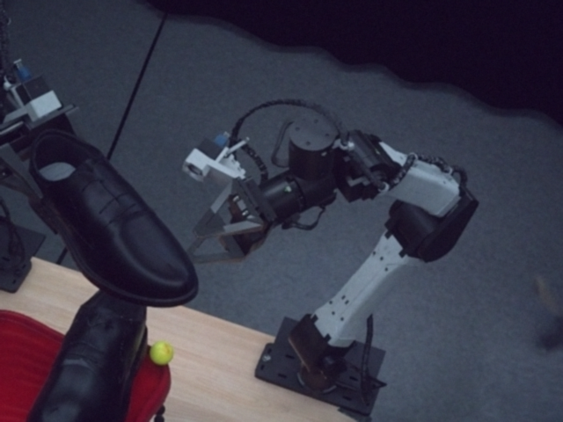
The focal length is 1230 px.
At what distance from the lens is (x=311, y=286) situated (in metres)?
2.994

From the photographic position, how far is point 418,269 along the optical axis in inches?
120.70

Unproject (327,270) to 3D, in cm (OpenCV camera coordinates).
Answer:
(11.4, 14.7, 303.2)

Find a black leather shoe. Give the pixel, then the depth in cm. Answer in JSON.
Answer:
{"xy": [114, 249], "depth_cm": 141.6}

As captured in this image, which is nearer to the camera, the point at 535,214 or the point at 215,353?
the point at 215,353

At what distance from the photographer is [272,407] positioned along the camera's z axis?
1.953m

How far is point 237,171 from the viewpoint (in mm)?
1543

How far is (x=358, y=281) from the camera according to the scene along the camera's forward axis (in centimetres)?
182.9

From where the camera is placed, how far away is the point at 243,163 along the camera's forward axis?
3233 millimetres

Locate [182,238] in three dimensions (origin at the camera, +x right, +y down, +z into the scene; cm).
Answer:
(-24.6, 6.9, 304.5)

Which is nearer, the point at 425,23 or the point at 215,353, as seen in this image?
the point at 215,353

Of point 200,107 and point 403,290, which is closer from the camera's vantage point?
point 403,290

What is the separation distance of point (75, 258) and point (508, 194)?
2002 millimetres

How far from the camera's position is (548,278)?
309.4 cm

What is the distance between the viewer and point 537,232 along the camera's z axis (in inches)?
125.65

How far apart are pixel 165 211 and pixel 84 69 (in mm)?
556

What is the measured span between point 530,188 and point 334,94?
23.82 inches

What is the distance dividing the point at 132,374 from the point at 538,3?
6.395 feet
